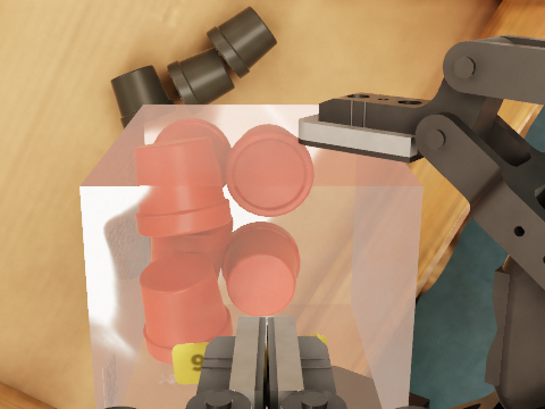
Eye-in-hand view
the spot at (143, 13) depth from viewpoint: 408 mm
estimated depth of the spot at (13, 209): 441 mm
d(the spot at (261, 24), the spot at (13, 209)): 182 mm
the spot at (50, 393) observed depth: 476 mm
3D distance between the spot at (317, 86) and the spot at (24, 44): 161 mm
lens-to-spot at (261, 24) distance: 384 mm
